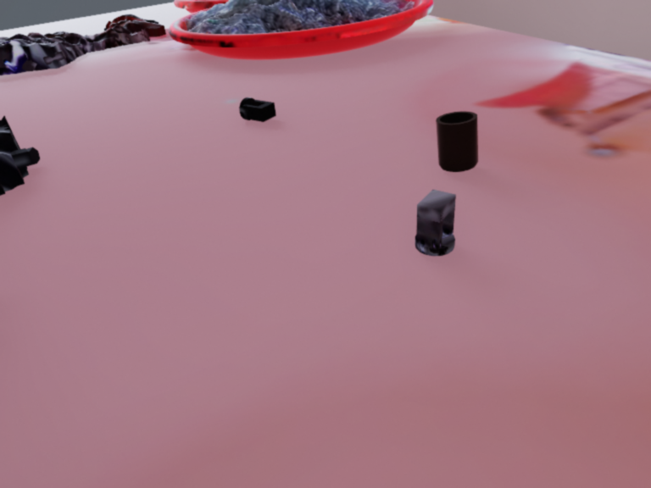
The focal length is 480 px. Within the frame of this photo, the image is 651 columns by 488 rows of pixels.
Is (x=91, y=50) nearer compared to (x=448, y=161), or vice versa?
(x=448, y=161)

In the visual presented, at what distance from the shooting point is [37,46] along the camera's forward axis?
15.66 inches

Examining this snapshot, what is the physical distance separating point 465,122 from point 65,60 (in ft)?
1.277

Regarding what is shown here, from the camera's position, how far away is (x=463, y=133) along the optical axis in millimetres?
170

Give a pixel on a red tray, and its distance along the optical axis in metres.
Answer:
(319, 46), 0.347 metres

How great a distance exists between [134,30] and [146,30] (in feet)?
0.039

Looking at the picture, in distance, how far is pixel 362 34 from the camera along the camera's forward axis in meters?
0.340

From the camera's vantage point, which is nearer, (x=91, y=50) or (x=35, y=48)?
(x=35, y=48)

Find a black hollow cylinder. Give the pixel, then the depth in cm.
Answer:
(462,141), 17.1 cm

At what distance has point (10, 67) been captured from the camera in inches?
15.80

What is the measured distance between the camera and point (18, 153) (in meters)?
0.206

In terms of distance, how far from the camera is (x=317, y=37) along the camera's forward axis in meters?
0.332

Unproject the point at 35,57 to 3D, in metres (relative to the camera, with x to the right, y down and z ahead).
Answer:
(-0.244, -0.157, 0.401)

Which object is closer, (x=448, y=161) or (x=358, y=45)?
(x=448, y=161)

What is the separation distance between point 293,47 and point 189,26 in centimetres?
13.0

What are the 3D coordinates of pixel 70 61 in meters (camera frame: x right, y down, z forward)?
(-0.227, -0.163, 0.426)

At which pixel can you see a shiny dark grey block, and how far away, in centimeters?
(431, 209), 13.0 centimeters

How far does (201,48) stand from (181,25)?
5.8cm

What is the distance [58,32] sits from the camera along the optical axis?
0.475 metres

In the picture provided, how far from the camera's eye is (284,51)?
349mm
